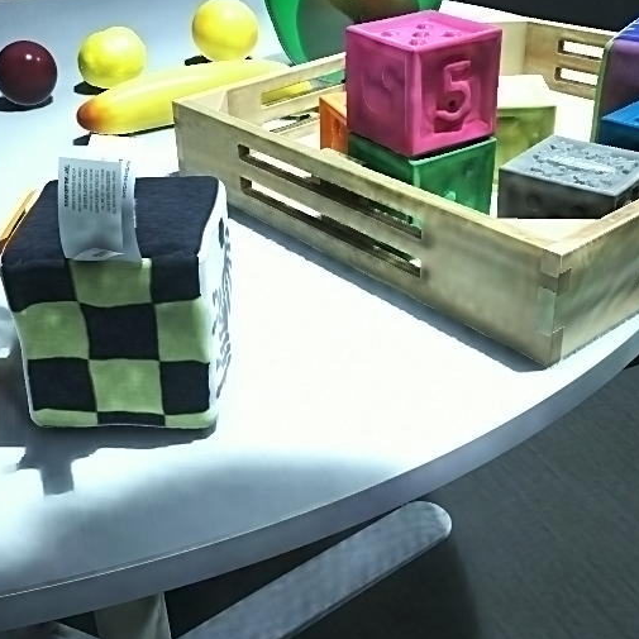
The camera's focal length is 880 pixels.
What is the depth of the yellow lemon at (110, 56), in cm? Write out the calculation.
Actual size ≈ 5.8 cm
Edges: (79, 69), (143, 44)
Apparent size = √((143 − 79)² + (69 − 44)²) = 69 px
Depth = focal length × actual size ÷ apparent size = 880 × 5.8 ÷ 69 = 74.0 cm
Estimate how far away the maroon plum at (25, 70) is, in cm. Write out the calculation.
Actual size ≈ 5.1 cm
Edges: (25, 40), (25, 105)
Apparent size = 105 − 40 = 65 px
Depth = focal length × actual size ÷ apparent size = 880 × 5.1 ÷ 65 = 69.0 cm
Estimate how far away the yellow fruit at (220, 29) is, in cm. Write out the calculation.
Actual size ≈ 6.0 cm
Edges: (191, 29), (259, 29)
Apparent size = 259 − 191 = 68 px
Depth = focal length × actual size ÷ apparent size = 880 × 6.0 ÷ 68 = 77.6 cm
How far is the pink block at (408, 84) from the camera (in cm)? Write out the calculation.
Actual size ≈ 7.4 cm
Edges: (345, 84), (498, 84)
Apparent size = 498 − 345 = 153 px
Depth = focal length × actual size ÷ apparent size = 880 × 7.4 ÷ 153 = 42.6 cm
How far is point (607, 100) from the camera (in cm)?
50.1
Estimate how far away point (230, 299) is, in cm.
37.1
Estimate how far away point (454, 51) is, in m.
0.403
